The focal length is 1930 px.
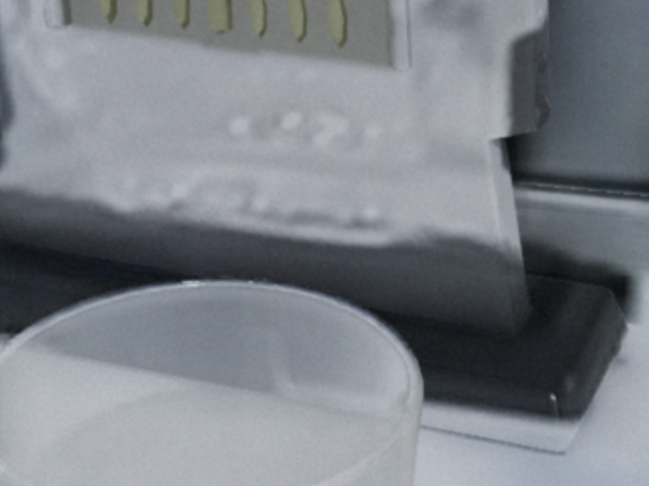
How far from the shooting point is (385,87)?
8.60 inches

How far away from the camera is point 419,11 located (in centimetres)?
21.3

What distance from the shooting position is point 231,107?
0.748ft

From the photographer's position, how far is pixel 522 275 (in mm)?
227

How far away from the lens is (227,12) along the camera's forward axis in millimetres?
222

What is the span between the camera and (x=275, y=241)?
23.3 centimetres

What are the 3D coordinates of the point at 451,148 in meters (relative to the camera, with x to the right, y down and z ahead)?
(0.014, -0.011, 0.218)

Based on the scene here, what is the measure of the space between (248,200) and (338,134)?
16 mm

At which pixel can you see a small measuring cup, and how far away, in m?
(175, 483), 0.200 m

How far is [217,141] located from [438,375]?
3.9cm

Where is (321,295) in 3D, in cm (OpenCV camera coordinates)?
(0.0, 0.5, 19.0)

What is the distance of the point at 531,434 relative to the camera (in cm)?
21.6

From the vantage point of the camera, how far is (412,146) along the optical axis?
220 millimetres

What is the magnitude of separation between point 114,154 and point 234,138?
17 mm

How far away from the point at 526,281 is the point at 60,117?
61 mm
